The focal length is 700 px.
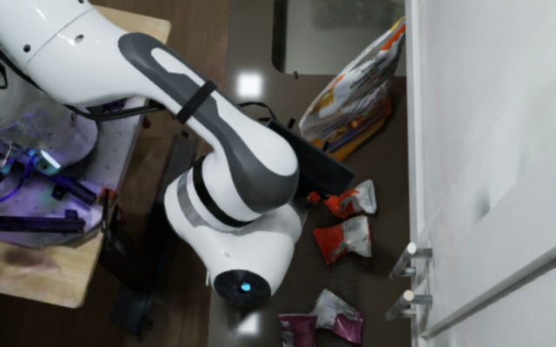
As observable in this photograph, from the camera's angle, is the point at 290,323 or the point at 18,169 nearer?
the point at 290,323

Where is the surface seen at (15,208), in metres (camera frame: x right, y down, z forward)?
(-0.550, 0.074, 1.473)

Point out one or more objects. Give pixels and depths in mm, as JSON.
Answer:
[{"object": "small snack pack", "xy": [367, 192], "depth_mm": 1342}]

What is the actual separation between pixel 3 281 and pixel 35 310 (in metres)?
0.861

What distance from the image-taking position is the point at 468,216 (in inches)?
23.25

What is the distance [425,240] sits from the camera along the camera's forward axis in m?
0.792

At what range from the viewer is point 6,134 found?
4.643 feet

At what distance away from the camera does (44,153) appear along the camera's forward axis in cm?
139.5

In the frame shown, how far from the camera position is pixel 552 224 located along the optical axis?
39.0 centimetres

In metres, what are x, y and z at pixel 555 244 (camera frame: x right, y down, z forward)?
(0.151, 0.039, 0.384)

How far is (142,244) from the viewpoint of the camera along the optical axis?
2.210 meters

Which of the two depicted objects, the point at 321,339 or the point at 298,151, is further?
the point at 321,339

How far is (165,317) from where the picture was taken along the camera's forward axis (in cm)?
222.1

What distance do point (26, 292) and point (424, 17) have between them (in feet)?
3.204

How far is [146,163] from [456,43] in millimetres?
1806

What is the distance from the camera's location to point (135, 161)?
2.395m

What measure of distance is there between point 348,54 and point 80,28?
1041mm

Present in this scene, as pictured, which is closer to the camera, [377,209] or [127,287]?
[377,209]
